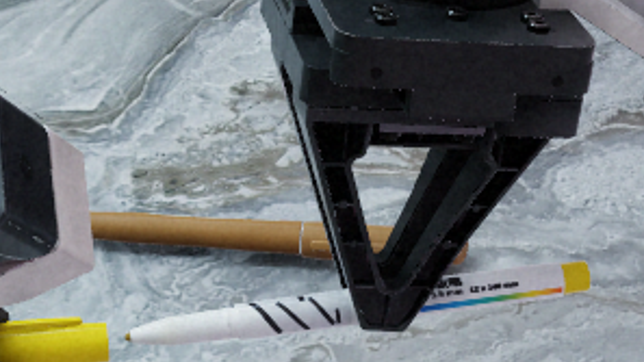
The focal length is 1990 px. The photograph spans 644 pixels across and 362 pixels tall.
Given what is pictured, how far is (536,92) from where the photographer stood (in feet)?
1.562

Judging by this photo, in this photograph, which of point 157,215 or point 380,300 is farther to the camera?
point 157,215

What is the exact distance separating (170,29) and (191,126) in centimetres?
6.6

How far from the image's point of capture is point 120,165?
75.8cm

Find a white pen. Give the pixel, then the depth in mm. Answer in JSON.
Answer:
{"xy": [282, 319], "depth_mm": 543}

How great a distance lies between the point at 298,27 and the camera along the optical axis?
0.508 meters

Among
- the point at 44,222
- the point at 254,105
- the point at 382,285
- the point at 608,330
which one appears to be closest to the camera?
the point at 44,222

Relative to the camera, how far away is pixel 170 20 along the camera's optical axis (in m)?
0.833

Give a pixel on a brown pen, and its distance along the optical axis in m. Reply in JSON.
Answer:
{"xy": [107, 226], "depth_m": 0.716}

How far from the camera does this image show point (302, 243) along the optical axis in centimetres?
71.0

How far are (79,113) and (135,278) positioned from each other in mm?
99

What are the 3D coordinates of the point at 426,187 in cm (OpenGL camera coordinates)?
(2.9, -0.2, -54.8)

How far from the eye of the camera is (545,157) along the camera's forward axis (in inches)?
30.27

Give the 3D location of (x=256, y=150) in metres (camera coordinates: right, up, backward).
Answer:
(-0.025, 0.012, -0.767)

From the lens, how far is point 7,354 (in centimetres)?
53.1

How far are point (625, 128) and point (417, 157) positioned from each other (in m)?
0.086

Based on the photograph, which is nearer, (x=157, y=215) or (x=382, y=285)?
(x=382, y=285)

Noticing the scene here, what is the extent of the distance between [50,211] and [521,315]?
1.020 feet

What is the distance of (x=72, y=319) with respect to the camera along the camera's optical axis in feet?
1.760

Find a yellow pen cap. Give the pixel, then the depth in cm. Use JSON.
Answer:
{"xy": [61, 350], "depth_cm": 53.4}
